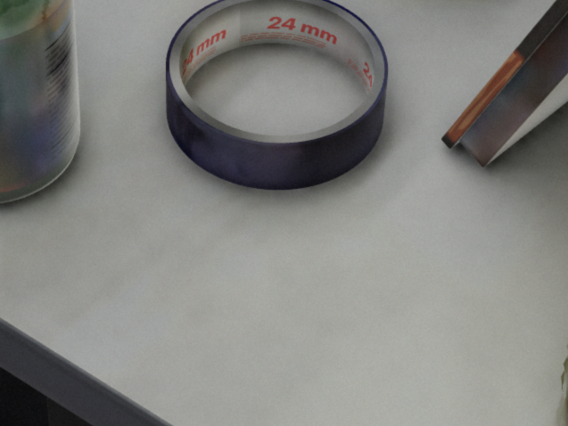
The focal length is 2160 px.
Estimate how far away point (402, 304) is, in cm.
79.7
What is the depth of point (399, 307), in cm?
79.6
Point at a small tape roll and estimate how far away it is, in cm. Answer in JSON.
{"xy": [185, 57], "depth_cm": 85.6}
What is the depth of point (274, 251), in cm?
81.1
